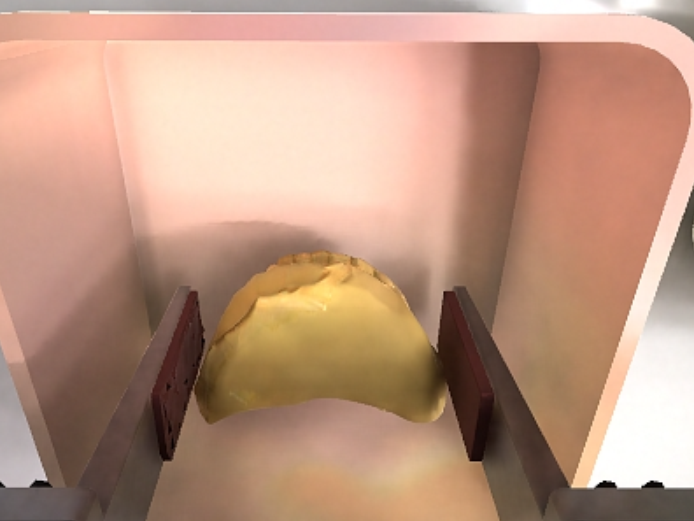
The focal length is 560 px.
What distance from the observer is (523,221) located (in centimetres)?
16.4

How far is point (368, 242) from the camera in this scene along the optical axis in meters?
0.175

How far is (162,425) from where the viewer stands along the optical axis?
0.126 meters

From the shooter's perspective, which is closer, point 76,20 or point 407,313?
point 76,20

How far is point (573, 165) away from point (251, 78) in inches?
3.35

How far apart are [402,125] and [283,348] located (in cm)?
6.9

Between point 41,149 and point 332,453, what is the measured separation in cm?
11.6

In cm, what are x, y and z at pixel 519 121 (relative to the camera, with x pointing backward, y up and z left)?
(-15.7, 3.9, -4.8)

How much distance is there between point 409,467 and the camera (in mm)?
169

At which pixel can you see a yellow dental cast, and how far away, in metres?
(262, 348), 0.141 metres

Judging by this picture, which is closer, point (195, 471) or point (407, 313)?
point (407, 313)

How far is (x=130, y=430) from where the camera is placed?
113 mm

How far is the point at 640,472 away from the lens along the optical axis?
238 millimetres

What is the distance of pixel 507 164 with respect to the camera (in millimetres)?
163

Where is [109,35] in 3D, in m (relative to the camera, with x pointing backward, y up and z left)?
(-0.083, 0.035, 0.037)

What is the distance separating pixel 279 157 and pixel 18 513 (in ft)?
0.344

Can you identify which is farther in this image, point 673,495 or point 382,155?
point 382,155

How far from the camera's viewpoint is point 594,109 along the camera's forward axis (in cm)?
12.4
